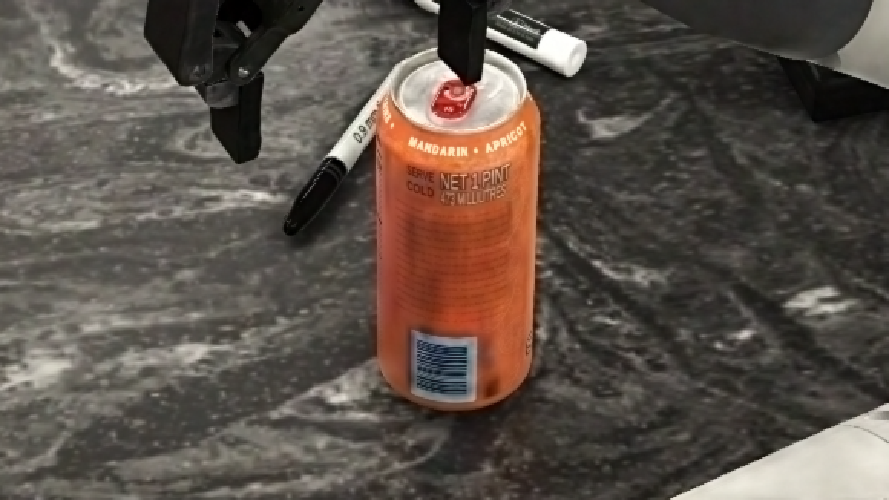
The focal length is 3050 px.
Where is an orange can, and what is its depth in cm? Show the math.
Pixel: (443, 309)
Endpoints: (377, 229), (536, 229)
Size in pixels = 536 − 377 = 159 px
Real size ≈ 6.5 cm
Depth = focal length × real size ÷ size in pixels = 3050 × 6.5 ÷ 159 = 124.7 cm
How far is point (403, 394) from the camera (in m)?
1.305
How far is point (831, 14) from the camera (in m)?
0.709
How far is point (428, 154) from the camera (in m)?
1.207
